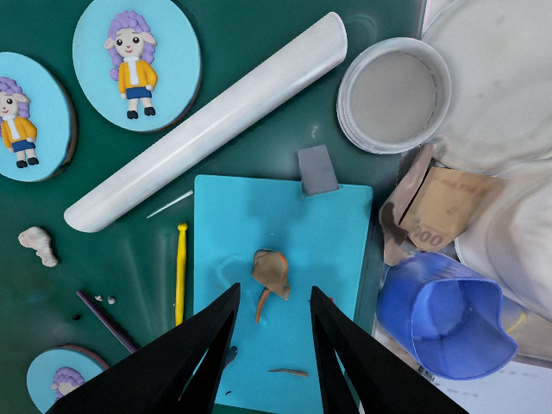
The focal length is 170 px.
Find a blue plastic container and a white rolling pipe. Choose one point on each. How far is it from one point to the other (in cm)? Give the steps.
Blue plastic container: at (447, 335), depth: about 13.7 cm
White rolling pipe: at (256, 95), depth: about 10.1 cm
Gap in the image plane: about 23.2 cm
Depth gap = 13.7 - 10.1 = 3.6 cm
Straight-line distance = sqrt(gap in the image plane^2 + depth gap^2) = sqrt(23.2^2 + 3.6^2) = 23.5 cm
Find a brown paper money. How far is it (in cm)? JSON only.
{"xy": [448, 215], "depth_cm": 12.2}
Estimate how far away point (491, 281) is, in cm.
10.4
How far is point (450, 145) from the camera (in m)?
0.120
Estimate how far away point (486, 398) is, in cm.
13.7
